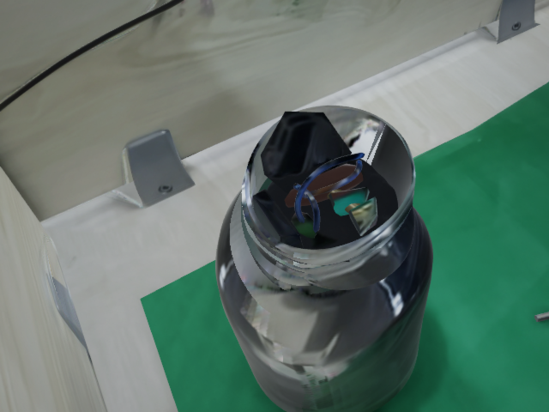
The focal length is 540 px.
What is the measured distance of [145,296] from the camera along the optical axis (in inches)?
14.86

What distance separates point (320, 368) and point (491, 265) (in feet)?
0.584

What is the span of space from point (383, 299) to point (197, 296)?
171mm

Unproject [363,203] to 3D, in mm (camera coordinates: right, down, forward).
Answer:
(36, -1, 219)

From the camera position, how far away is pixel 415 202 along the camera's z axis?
0.401 metres

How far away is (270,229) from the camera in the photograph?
8.55 inches

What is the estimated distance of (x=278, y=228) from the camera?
21.1 centimetres

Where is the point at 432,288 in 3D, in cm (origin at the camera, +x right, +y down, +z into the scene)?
(10.5, 5.5, 35.8)

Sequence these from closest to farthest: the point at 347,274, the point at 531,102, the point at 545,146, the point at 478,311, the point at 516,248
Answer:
the point at 347,274
the point at 478,311
the point at 516,248
the point at 545,146
the point at 531,102

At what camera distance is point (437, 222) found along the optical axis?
1.274 ft

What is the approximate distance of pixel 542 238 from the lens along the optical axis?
0.372 m

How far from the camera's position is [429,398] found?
316mm

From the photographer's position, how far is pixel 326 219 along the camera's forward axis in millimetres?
229

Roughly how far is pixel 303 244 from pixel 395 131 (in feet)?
0.198

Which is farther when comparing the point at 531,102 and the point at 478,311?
the point at 531,102

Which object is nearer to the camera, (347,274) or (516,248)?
(347,274)

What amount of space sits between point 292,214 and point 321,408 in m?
0.129
